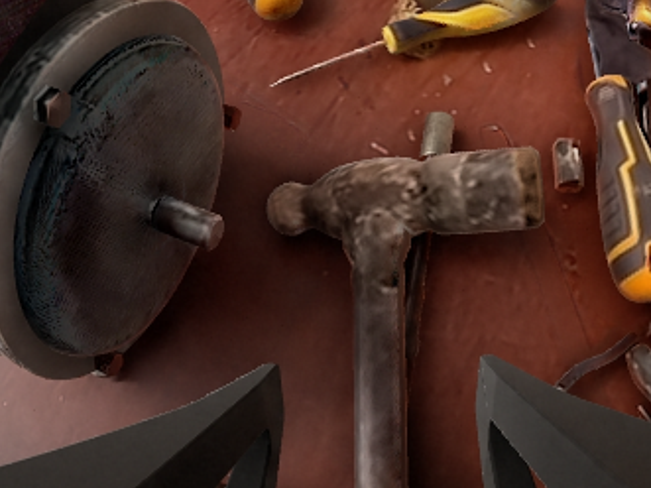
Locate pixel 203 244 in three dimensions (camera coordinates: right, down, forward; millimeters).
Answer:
(-31, 0, 141)

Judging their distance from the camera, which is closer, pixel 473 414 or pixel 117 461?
pixel 117 461

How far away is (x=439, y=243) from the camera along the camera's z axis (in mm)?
204

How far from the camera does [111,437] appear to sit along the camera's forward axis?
6.5cm

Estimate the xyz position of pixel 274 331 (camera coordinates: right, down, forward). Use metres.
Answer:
(-0.018, 0.031, 0.200)

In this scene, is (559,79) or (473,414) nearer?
(473,414)

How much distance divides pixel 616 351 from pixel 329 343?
4.01 inches

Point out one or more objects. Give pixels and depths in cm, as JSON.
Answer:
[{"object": "hammer", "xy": [473, 187], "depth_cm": 16.9}]

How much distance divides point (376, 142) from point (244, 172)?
5.4cm

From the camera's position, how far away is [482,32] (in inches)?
8.78

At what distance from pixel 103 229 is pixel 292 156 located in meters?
0.105

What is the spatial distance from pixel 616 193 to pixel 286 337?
12.7 cm

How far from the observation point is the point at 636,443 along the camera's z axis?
0.171 ft

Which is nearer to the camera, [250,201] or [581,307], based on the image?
[581,307]

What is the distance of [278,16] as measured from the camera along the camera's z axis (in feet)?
0.759

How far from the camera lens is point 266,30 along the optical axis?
0.243 meters

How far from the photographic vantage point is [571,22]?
0.229 meters

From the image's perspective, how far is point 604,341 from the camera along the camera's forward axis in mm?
185
